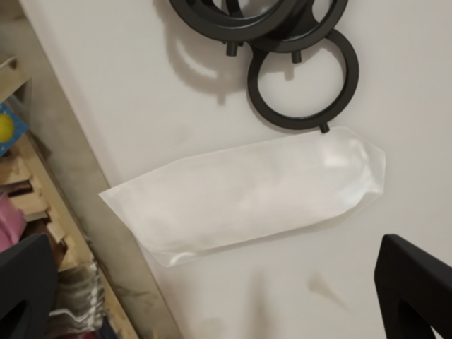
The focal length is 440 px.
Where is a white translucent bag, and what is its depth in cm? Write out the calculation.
Pixel: (345, 173)
Endpoints: (125, 224), (385, 164)
Span in pixels = sqrt((385 - 125)**2 + (224 - 164)**2) = 267 px
True span ~ 15.3 cm
Distance from the camera = focal length * true span / span in pixels = 440 * 15.3 / 267 = 25.2 cm
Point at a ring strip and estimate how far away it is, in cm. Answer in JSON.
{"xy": [256, 58], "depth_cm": 20.9}
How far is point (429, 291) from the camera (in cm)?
7.9
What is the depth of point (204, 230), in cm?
24.9
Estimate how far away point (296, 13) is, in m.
0.186
